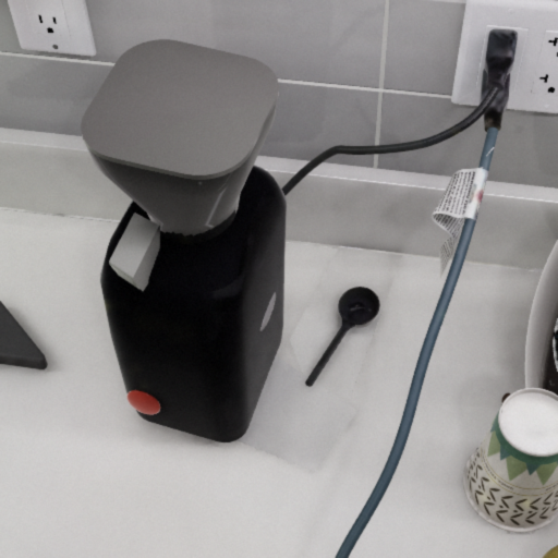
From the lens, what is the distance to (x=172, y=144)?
2.292ft

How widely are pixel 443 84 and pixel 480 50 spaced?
55 mm

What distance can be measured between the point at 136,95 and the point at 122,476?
0.369m

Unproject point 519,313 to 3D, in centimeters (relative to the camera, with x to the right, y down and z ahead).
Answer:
(23.4, 3.3, 103.2)

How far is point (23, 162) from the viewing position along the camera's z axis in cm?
106.0

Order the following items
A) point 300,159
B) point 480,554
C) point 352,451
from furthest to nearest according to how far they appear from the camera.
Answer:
point 300,159, point 352,451, point 480,554

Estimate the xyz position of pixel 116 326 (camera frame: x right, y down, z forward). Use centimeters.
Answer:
(-12.9, 3.7, 83.8)

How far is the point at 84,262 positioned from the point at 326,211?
0.252m

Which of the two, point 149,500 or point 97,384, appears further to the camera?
point 97,384

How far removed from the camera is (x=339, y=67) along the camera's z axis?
0.914 m

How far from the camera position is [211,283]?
2.566ft

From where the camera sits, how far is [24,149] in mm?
1044

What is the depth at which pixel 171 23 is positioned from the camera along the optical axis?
0.906 m

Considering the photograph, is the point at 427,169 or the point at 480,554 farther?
the point at 427,169

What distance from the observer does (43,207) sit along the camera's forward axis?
111.4 cm

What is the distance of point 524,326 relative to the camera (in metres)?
1.022

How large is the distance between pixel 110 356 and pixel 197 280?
260 millimetres
